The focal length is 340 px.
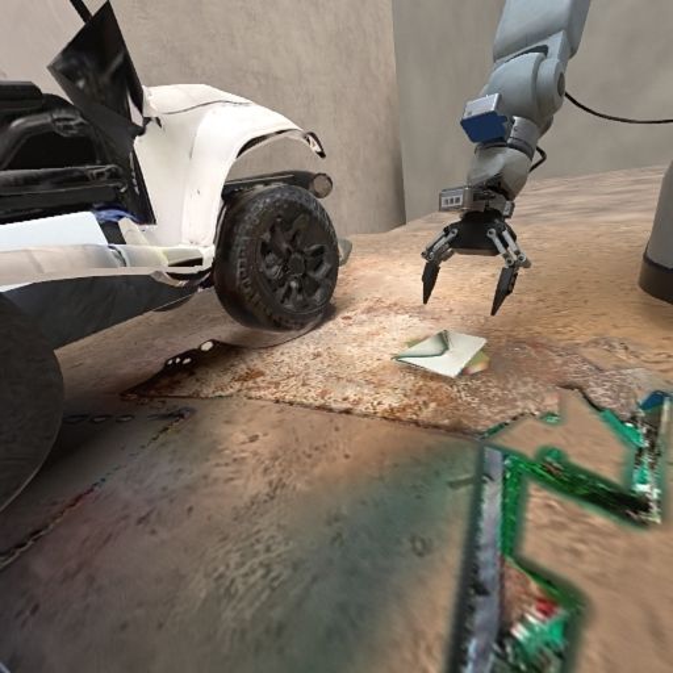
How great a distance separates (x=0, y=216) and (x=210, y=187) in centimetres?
24.9

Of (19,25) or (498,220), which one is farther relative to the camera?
(19,25)

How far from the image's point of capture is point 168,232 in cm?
49.1

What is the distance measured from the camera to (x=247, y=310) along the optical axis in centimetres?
59.6

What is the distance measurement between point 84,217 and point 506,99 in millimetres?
517

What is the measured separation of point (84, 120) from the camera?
402mm

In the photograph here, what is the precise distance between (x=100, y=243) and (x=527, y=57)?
55.3 cm

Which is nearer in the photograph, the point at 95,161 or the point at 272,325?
the point at 95,161

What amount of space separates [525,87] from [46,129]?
55.6 centimetres

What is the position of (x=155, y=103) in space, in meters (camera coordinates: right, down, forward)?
(-0.257, -0.332, 0.484)

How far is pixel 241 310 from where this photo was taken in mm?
603

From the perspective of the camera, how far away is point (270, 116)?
593 mm

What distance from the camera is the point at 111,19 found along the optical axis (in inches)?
14.39

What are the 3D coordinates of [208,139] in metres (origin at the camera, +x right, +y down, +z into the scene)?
(-0.195, -0.299, 0.518)

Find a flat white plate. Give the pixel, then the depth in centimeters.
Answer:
[455, 356], 48.7 centimeters

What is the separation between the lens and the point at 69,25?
0.42 m

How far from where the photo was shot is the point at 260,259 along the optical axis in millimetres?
571
